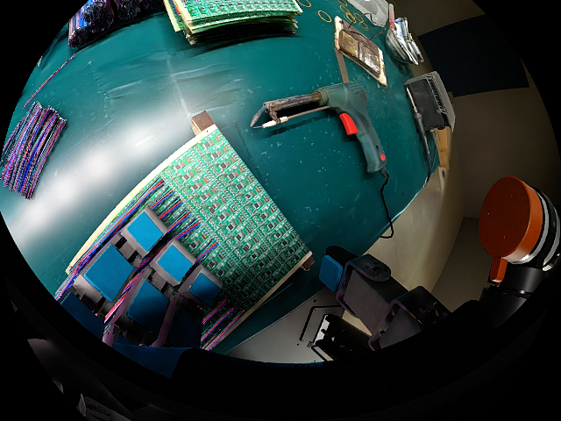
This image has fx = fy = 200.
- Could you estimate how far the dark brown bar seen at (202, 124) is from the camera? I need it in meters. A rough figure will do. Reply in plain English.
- Looks like 0.16 metres.
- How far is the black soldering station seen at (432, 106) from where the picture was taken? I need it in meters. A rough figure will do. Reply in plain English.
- I'd estimate 0.35 metres.
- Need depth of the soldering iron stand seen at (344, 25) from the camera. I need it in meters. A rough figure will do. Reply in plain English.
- Roughly 0.26 metres.
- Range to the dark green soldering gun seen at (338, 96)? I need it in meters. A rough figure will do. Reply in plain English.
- Somewhere near 0.23 metres.
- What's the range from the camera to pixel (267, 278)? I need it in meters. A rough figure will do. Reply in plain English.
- The camera is 0.19 metres from pixel (267, 278).
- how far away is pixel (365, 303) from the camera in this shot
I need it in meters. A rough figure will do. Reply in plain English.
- 0.10 metres or so.
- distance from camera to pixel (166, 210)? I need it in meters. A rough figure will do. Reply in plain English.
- The depth is 0.14 metres.
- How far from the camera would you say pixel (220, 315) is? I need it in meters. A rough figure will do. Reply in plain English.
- The depth is 0.17 metres.
